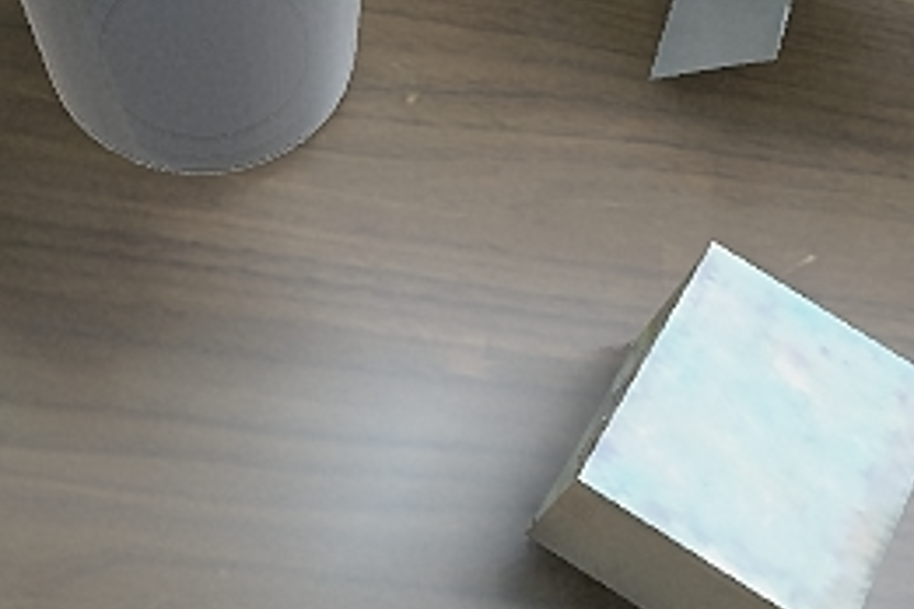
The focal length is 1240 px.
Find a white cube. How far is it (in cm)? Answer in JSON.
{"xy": [709, 491], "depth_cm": 21.1}
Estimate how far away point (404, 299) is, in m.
0.272
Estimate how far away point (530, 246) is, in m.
0.283
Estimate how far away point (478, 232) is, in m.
0.282
